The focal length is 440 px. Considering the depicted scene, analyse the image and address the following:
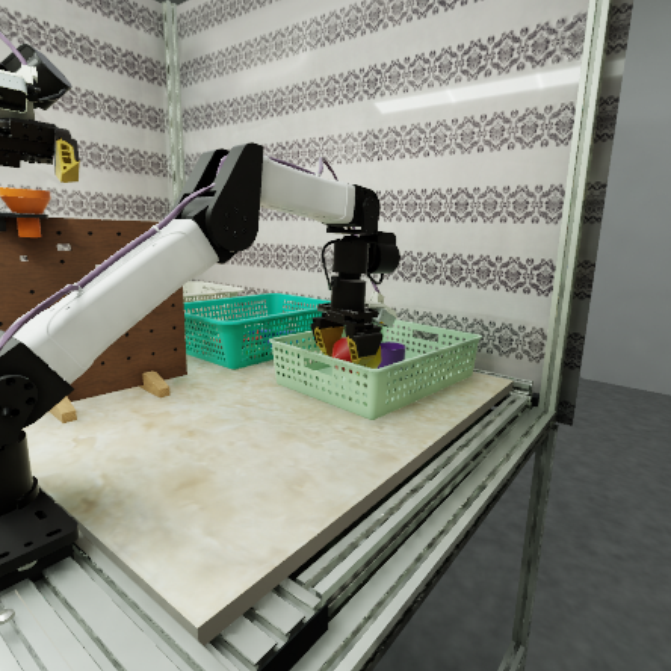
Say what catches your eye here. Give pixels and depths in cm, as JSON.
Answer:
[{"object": "light green plastic basket", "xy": [408, 387], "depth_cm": 70.0}, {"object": "teal plastic basket", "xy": [235, 361], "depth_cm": 87.6}]

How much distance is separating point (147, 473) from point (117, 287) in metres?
0.215

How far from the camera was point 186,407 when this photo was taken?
27.58 inches

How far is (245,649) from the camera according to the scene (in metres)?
0.320

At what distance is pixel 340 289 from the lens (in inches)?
27.64

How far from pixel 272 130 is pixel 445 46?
1.673 ft

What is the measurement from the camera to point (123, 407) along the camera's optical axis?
27.51 inches

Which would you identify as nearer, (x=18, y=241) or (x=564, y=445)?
(x=18, y=241)

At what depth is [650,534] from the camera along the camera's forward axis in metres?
1.567

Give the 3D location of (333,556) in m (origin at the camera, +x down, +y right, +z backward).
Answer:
(0.204, -0.001, -0.407)

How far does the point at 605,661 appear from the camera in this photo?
109.7cm

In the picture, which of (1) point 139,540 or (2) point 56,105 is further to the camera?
(2) point 56,105

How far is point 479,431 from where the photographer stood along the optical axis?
0.680 meters

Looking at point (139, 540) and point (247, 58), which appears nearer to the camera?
point (139, 540)

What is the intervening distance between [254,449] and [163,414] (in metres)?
0.187

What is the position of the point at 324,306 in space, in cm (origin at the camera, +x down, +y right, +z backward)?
(-4.9, -1.7, -73.7)

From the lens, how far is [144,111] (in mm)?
1372

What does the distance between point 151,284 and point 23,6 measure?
3.767 ft
